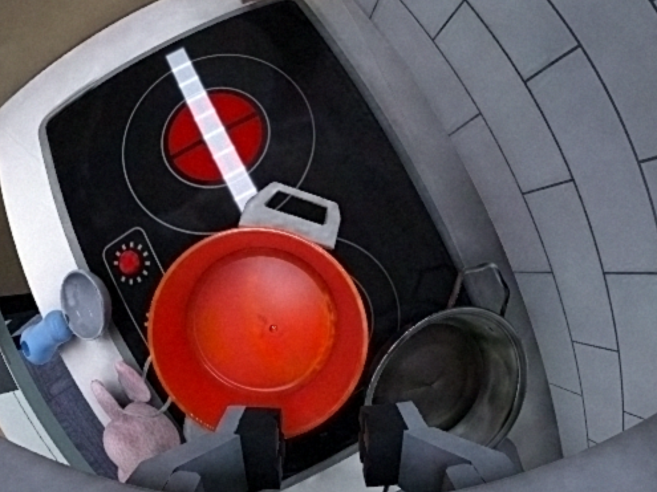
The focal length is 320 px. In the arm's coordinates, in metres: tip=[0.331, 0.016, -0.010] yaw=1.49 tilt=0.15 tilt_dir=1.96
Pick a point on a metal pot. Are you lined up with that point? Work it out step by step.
Metal pot: pixel (451, 369)
Going straight down, the gripper lands at: (300, 358)
Error right in the image ≈ 0.089 m
Error up in the image ≈ -0.016 m
Image right, in the arm's axes = (cos(yaw), sin(yaw)) = (cos(1.49), sin(1.49)) = (0.081, 0.997)
Image up, in the arm's axes = (-sin(yaw), cos(yaw)) = (-0.997, 0.081)
Move = error right · image right + error up · image up = 0.089 · (0.081, 0.997) + (-0.016) · (-0.997, 0.081) = (0.023, 0.087) m
Target = tip + move = (0.331, 0.016) + (0.023, 0.087) = (0.354, 0.103) m
Length of the move = √(0.023² + 0.087²) = 0.090 m
Lined up (within 0.02 m)? 0.090 ≥ 0.02, so no
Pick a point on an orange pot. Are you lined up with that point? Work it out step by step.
Orange pot: pixel (271, 316)
Going straight down, the gripper lands at: (300, 358)
Error right in the image ≈ -0.013 m
Error up in the image ≈ 0.022 m
Image right, in the arm's axes = (cos(yaw), sin(yaw)) = (cos(1.49), sin(1.49)) = (0.081, 0.997)
Image up, in the arm's axes = (-sin(yaw), cos(yaw)) = (-0.997, 0.081)
Move = error right · image right + error up · image up = -0.013 · (0.081, 0.997) + 0.022 · (-0.997, 0.081) = (-0.023, -0.011) m
Target = tip + move = (0.331, 0.016) + (-0.023, -0.011) = (0.308, 0.005) m
Length of the move = √((-0.023)² + (-0.011)²) = 0.025 m
Lined up (within 0.02 m)? 0.025 ≥ 0.02, so no
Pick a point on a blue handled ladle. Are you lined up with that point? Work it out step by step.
Blue handled ladle: pixel (93, 299)
Going straight down, the gripper lands at: (300, 358)
Error right in the image ≈ -0.111 m
Error up in the image ≈ 0.030 m
Image right, in the arm's axes = (cos(yaw), sin(yaw)) = (cos(1.49), sin(1.49)) = (0.081, 0.997)
Image up, in the arm's axes = (-sin(yaw), cos(yaw)) = (-0.997, 0.081)
Move = error right · image right + error up · image up = -0.111 · (0.081, 0.997) + 0.030 · (-0.997, 0.081) = (-0.039, -0.108) m
Target = tip + move = (0.331, 0.016) + (-0.039, -0.108) = (0.292, -0.092) m
Length of the move = √((-0.039)² + (-0.108)²) = 0.115 m
Lined up (within 0.02 m)? 0.115 ≥ 0.02, so no
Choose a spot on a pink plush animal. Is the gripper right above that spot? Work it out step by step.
Pink plush animal: pixel (122, 435)
Going straight down, the gripper lands at: (300, 358)
Error right in the image ≈ -0.091 m
Error up in the image ≈ -0.036 m
Image right, in the arm's axes = (cos(yaw), sin(yaw)) = (cos(1.49), sin(1.49)) = (0.081, 0.997)
Image up, in the arm's axes = (-sin(yaw), cos(yaw)) = (-0.997, 0.081)
Move = error right · image right + error up · image up = -0.091 · (0.081, 0.997) + (-0.036) · (-0.997, 0.081) = (0.029, -0.094) m
Target = tip + move = (0.331, 0.016) + (0.029, -0.094) = (0.360, -0.078) m
Length of the move = √(0.029² + (-0.094)²) = 0.098 m
Lined up (within 0.02 m)? 0.098 ≥ 0.02, so no
